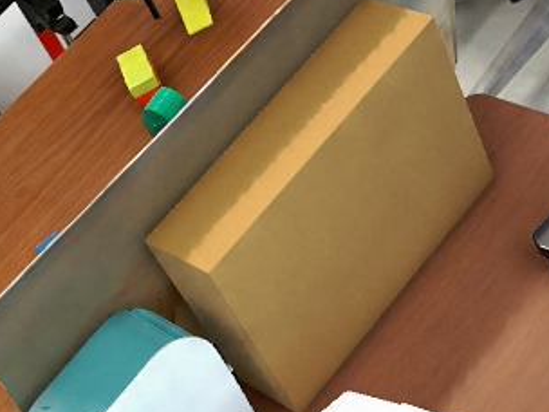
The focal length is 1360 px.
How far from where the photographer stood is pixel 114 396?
1.089 meters

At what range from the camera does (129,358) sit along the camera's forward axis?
1.110 m

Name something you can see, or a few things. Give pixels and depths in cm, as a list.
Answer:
- carton (345,165): 116.9 cm
- white teal box (150,402): 111.1 cm

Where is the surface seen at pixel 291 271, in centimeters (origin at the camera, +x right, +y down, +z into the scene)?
(1.5, 5.7, 116.3)

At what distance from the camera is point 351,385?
1239 millimetres

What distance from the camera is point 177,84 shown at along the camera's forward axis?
1.387m

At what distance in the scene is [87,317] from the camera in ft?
3.730

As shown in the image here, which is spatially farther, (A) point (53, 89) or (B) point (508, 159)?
(A) point (53, 89)

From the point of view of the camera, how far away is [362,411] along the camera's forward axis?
110.0 centimetres

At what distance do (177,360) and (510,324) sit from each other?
30.8cm

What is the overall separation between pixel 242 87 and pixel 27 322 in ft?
0.889

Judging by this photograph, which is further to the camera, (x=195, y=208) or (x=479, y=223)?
(x=479, y=223)

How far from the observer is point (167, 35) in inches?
57.03

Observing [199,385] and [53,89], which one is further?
[53,89]

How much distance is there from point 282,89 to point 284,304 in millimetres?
191

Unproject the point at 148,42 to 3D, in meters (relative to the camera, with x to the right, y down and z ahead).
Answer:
(-0.135, -0.176, 1.452)

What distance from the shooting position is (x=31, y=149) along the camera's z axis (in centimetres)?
140.7

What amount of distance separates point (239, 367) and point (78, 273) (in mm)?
222
